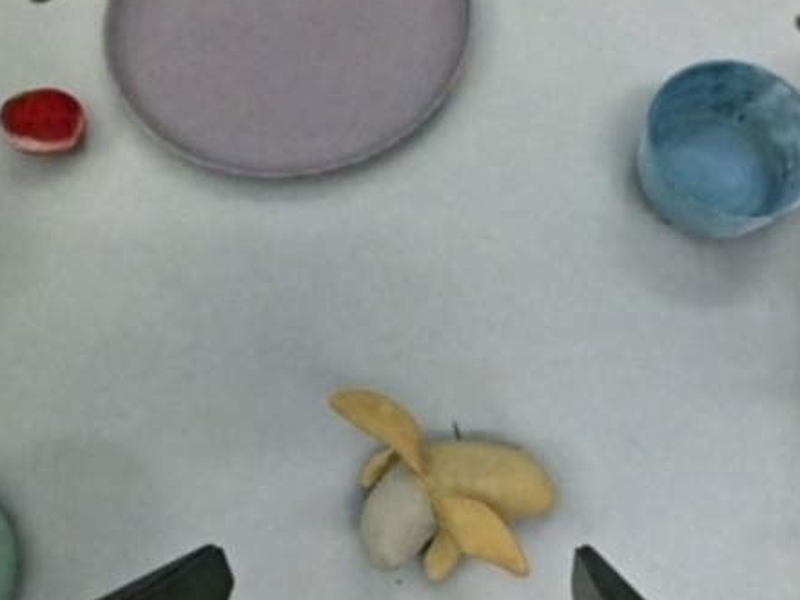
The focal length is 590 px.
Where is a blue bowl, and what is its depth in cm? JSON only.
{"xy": [701, 136], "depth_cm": 42.8}
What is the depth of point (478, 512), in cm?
29.7
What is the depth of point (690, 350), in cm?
38.2
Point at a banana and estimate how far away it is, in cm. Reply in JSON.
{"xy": [465, 479], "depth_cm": 30.7}
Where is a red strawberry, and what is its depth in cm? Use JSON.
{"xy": [48, 124], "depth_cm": 38.4}
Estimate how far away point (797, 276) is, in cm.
40.1
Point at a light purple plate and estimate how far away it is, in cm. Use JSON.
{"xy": [370, 42], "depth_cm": 44.5}
